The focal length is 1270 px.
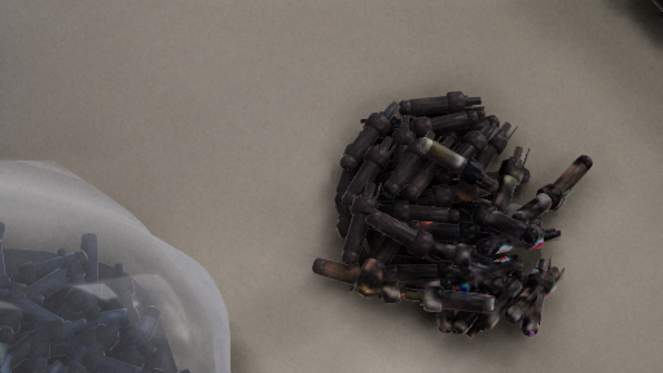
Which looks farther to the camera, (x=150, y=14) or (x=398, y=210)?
(x=150, y=14)

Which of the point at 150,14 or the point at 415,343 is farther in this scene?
the point at 150,14

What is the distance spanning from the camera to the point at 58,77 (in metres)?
0.303

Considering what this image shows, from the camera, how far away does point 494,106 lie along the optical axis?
0.299m

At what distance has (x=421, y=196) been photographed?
0.932 feet

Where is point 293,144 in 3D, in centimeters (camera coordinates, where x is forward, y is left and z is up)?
(29.5, 0.9, 1.0)

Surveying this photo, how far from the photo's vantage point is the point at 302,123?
11.71 inches

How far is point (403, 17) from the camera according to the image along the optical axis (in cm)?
31.0

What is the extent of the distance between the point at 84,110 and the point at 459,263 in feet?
0.313

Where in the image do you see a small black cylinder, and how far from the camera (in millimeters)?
(468,302), 266 millimeters

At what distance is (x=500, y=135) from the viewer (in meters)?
0.290

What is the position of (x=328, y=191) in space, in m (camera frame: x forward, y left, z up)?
(0.290, 0.001, -0.001)

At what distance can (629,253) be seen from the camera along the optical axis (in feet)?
0.929

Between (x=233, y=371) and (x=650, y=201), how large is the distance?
0.102m

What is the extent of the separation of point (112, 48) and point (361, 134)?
0.067 m

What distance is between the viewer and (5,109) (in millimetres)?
299

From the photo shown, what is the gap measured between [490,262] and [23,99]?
0.116m
